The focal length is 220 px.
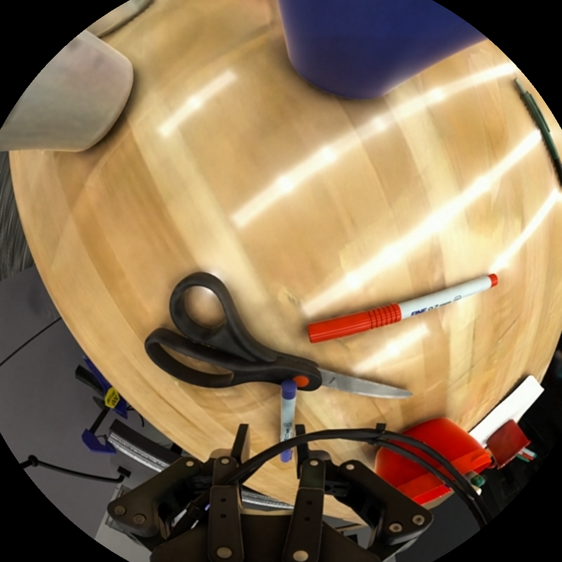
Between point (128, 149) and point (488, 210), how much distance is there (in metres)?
0.229

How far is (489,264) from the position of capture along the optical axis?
107 mm

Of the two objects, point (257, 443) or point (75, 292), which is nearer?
point (75, 292)

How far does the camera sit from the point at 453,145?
0.083 meters

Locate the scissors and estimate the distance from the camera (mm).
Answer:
(277, 369), 119 mm

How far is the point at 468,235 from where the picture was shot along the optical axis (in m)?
0.102

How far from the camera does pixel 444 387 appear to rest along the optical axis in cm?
14.9

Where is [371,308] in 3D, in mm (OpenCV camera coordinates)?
(53, 16, 121)

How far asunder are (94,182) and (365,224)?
0.554ft

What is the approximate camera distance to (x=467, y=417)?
0.177 metres

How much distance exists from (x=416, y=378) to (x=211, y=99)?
9.22 inches

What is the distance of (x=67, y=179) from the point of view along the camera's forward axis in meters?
0.093

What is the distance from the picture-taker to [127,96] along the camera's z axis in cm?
7.0

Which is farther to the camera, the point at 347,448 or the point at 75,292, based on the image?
the point at 347,448

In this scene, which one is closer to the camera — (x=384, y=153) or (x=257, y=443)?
(x=384, y=153)

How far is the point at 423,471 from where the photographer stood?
108 millimetres

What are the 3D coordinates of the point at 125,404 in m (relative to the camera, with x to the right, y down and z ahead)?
(-0.375, 0.299, 0.378)

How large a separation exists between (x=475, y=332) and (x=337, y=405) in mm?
131

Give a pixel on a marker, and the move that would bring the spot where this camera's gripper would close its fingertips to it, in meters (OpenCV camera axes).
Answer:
[287,420], offset (0.010, -0.015, -0.001)
